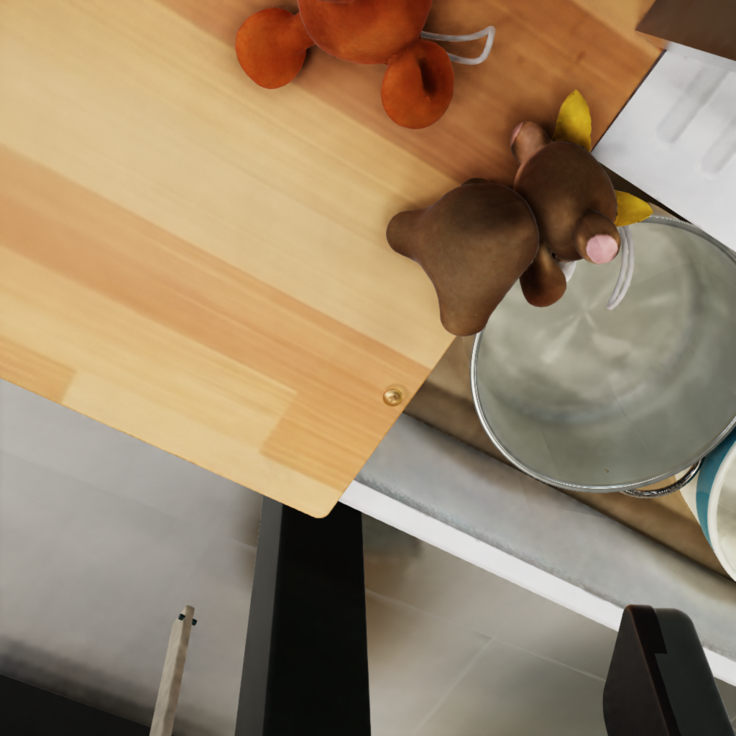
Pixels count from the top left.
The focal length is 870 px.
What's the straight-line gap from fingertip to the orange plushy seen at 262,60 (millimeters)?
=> Roughly 162mm
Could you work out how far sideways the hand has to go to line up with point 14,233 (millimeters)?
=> 99mm to the left
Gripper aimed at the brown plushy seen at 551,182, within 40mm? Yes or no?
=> No
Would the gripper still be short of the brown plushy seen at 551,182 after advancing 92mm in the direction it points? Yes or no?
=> Yes
